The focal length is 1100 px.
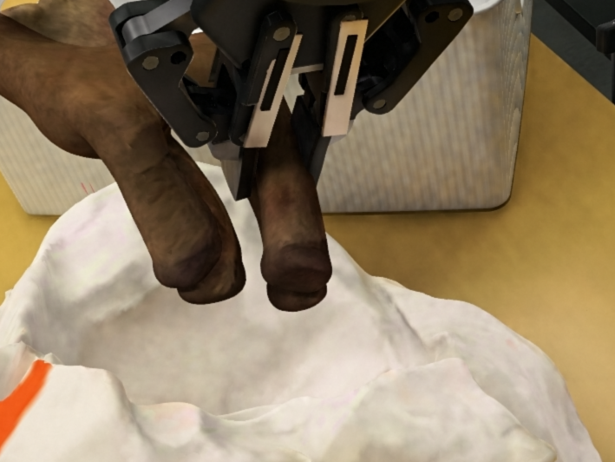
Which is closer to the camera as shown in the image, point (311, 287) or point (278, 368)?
point (311, 287)

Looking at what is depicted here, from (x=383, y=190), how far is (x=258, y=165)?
27.0 cm

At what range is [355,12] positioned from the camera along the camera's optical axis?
384 millimetres

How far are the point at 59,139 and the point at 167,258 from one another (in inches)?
2.68

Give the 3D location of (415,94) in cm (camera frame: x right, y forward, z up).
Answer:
(6.4, 65.5, 8.1)

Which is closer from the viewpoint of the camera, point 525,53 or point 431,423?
point 431,423

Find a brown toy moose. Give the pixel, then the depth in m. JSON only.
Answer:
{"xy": [54, 38], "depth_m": 0.489}

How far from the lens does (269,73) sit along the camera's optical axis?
39.3 cm

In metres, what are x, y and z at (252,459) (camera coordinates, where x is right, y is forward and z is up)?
(-0.018, 0.366, -0.076)

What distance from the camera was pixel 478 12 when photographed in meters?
0.602

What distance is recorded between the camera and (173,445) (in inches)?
14.39

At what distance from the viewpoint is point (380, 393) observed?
15.82 inches

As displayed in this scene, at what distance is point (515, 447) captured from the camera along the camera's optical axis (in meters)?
0.405

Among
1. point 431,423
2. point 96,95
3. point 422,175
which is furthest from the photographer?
point 422,175

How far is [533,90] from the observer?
2.621ft

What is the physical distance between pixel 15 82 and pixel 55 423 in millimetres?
152

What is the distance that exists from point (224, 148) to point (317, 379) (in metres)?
0.181

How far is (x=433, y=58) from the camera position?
425mm
